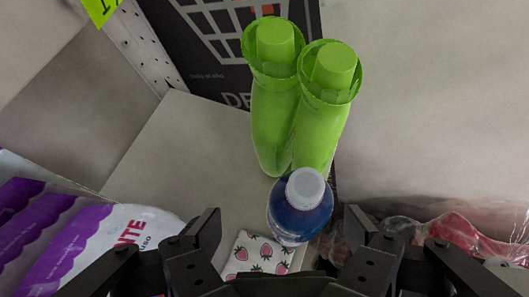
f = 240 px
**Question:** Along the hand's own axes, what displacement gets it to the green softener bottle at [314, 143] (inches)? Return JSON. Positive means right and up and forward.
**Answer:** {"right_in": 1.4, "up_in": 1.3, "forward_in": 5.1}

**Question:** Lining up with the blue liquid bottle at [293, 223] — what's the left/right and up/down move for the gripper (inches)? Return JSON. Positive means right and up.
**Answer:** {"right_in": 0.4, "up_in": -1.3}

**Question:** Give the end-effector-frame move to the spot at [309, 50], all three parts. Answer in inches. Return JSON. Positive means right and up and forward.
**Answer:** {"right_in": 1.0, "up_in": 5.0, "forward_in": 4.1}

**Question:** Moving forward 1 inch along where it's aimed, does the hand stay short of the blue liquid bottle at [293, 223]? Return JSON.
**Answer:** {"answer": true}

